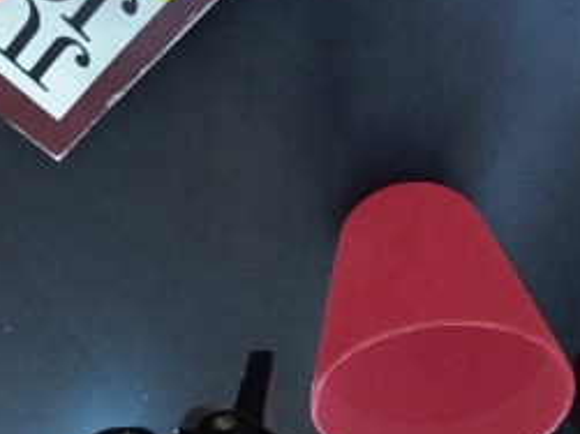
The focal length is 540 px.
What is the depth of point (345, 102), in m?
0.185
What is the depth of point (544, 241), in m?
0.223
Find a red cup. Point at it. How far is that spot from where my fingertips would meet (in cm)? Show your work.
Where the fingertips would meet: at (415, 363), depth ≈ 16.9 cm
Red cup: at (479, 395), depth ≈ 19.3 cm
Ahead = object depth - fingertip depth = 19.3 - 16.9 = 2.4 cm
Right of the fingertips ≈ 2.8 cm
Down from the fingertips ≈ 1.6 cm
Straight-line distance = sqrt(ahead^2 + right^2 + down^2) = sqrt(2.4^2 + 2.8^2 + 1.6^2) = 4.0 cm
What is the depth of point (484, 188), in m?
0.207
